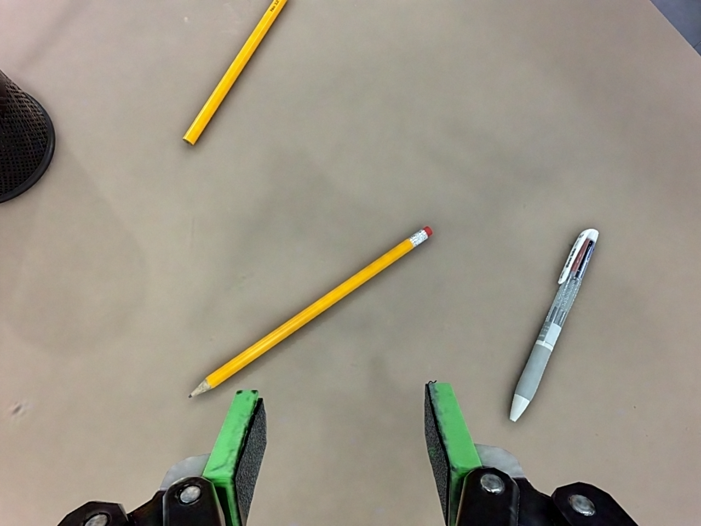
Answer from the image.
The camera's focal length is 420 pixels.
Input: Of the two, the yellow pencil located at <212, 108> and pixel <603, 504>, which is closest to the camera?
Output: pixel <603, 504>
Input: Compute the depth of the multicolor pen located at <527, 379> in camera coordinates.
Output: 26.5 cm
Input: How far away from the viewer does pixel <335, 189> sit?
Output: 28.6 cm
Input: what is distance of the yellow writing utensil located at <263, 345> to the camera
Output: 25.3 cm
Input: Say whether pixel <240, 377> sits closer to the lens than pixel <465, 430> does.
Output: no
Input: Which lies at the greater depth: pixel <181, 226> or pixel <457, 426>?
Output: pixel <181, 226>
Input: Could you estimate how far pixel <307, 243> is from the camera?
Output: 27.6 cm
